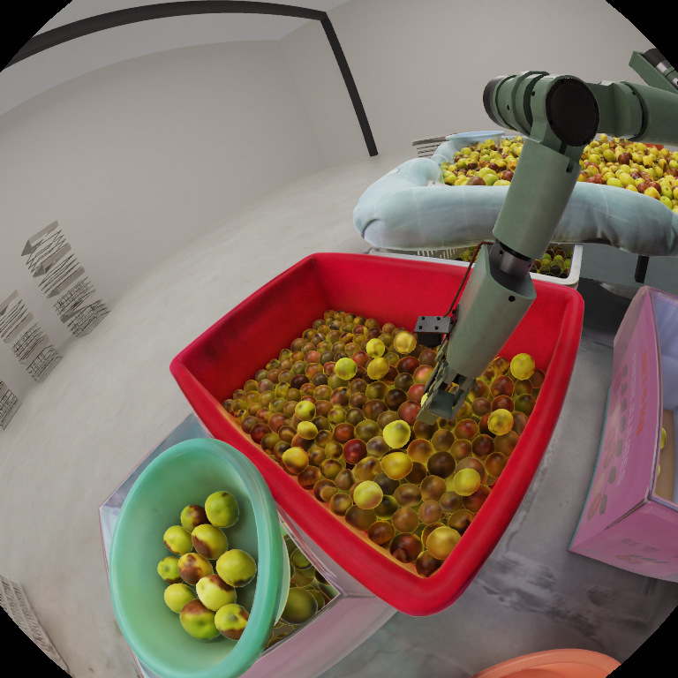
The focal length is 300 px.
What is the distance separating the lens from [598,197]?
0.290 m

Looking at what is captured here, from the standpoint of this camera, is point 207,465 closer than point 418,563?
No

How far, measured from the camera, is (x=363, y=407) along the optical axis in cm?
43.8

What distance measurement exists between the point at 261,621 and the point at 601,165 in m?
1.021

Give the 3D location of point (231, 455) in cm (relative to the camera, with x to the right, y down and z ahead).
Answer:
(-10.4, 11.3, 26.0)

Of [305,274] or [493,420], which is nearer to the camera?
[493,420]

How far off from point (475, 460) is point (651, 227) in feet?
1.447

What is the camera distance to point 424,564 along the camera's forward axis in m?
0.235

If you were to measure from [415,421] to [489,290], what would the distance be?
25.2 centimetres

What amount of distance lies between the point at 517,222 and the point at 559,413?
0.159 meters

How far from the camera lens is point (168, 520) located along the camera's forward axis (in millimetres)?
301

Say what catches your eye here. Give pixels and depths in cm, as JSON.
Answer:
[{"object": "jujube", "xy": [395, 435], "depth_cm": 33.9}]

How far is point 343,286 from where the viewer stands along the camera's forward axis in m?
0.593

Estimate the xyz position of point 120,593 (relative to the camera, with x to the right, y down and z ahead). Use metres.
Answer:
(-0.259, 0.302, 0.188)

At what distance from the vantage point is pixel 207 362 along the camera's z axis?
0.504 m

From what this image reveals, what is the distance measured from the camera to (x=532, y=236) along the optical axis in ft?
0.562

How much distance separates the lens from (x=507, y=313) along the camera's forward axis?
191mm

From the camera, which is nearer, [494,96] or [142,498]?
[494,96]
